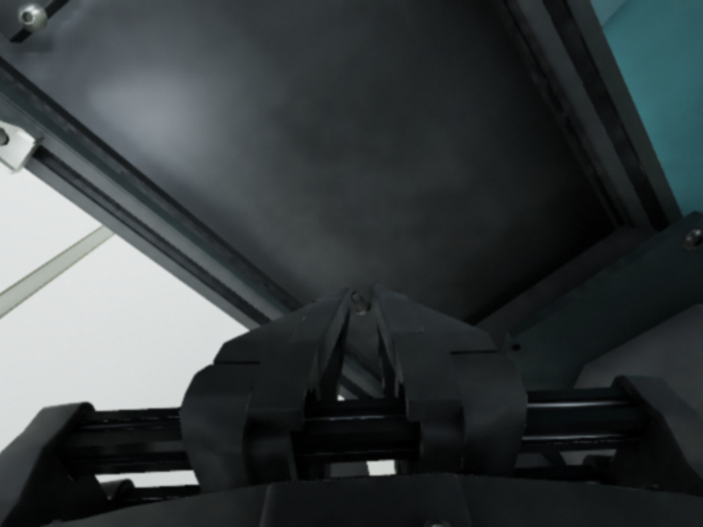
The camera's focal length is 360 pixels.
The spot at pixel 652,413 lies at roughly 8 cm from the camera.
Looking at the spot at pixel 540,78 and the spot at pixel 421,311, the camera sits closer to the spot at pixel 421,311.
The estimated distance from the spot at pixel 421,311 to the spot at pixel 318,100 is 10 cm.
